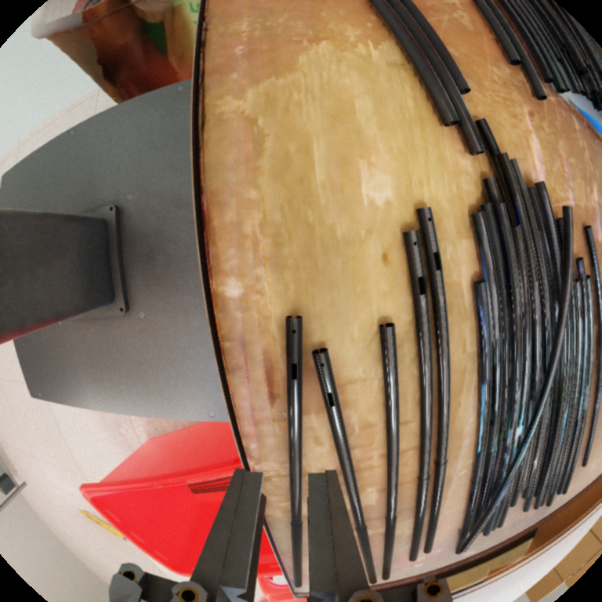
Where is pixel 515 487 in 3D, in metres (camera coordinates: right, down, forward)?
(0.226, 0.197, 0.173)

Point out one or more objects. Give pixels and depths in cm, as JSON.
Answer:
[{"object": "heaped thin tube", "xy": [504, 403], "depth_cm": 15.2}, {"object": "thin black tube", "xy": [293, 413], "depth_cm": 15.0}]

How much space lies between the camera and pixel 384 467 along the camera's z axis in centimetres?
16.8

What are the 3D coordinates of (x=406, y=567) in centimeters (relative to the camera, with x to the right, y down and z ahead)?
(13.6, 34.4, 20.8)

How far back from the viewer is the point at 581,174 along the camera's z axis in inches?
4.96

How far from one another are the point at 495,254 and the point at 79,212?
55.6 centimetres

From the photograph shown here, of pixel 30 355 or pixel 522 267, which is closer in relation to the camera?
pixel 522 267

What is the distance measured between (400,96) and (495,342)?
166 millimetres

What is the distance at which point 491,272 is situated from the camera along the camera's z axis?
0.134m

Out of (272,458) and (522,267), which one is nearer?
(522,267)

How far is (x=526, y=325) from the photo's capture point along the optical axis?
13.5 centimetres

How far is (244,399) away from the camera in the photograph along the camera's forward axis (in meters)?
0.157

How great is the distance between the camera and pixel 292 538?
0.178m

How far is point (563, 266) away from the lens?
0.123 m

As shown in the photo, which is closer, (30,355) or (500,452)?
(500,452)

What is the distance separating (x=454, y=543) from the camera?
0.200m

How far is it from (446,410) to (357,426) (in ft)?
0.200

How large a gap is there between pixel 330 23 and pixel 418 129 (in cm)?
9.9
